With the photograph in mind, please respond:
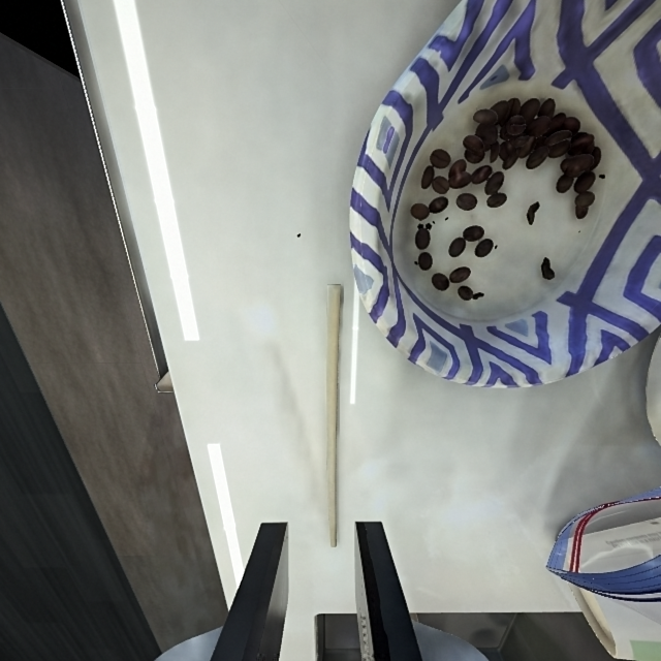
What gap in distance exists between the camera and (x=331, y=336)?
0.509 feet

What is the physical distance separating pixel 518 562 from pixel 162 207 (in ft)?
1.253

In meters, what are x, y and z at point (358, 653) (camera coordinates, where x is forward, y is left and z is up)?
(0.625, -0.066, -0.751)

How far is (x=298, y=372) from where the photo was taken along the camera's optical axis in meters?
0.167

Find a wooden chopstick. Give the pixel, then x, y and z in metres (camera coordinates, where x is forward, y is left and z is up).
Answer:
(335,307), at (0.149, -0.003, 0.013)

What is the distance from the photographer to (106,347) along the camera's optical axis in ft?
3.612

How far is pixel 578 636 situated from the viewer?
43.4cm

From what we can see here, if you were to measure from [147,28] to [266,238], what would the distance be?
0.090 m

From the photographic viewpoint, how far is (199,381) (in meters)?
0.169

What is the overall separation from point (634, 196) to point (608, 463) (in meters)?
0.187

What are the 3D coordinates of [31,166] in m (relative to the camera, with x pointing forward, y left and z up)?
(0.866, 0.964, 0.528)

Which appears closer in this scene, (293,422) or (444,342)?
(444,342)

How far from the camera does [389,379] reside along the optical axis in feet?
0.556

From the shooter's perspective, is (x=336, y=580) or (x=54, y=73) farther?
(x=54, y=73)

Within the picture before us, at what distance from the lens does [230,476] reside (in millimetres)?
199

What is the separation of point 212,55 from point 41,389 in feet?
5.424

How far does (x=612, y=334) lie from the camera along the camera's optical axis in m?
0.121

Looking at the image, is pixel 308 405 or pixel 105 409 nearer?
pixel 308 405
